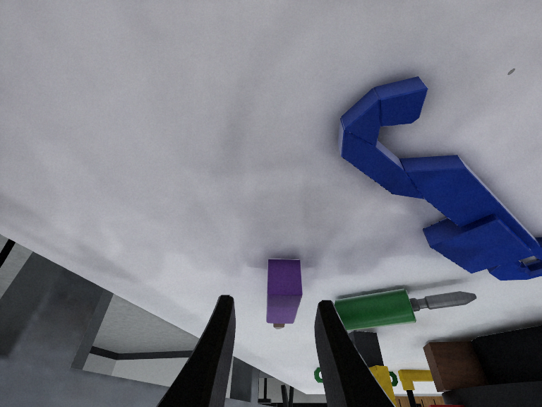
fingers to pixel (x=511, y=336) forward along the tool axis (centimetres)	3.8
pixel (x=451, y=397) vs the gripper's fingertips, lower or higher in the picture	lower
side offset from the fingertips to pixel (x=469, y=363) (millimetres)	right by 169
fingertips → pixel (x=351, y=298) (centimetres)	6.1
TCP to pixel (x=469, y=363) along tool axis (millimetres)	36
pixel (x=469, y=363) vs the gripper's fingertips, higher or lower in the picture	lower
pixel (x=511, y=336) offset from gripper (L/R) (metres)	right by 0.188
